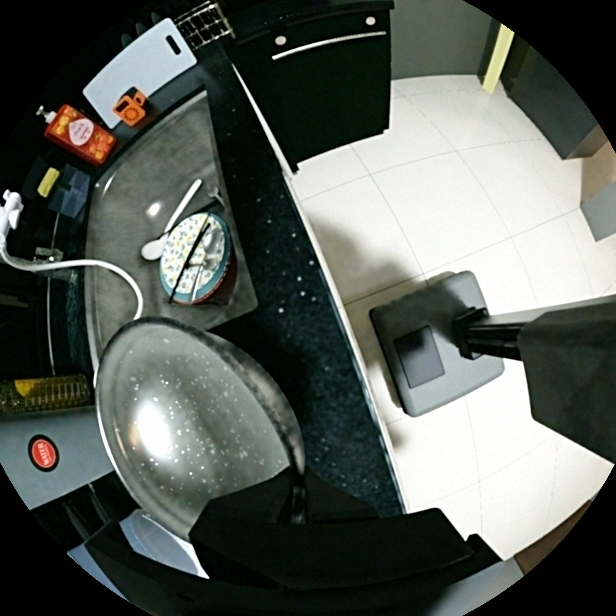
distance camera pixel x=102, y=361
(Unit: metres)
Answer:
About 0.129m
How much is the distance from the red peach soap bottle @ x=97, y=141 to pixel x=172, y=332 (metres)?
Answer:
About 0.696m
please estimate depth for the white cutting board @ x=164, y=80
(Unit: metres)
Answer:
About 0.378m
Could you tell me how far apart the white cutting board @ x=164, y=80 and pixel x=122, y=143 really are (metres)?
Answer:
About 0.255m
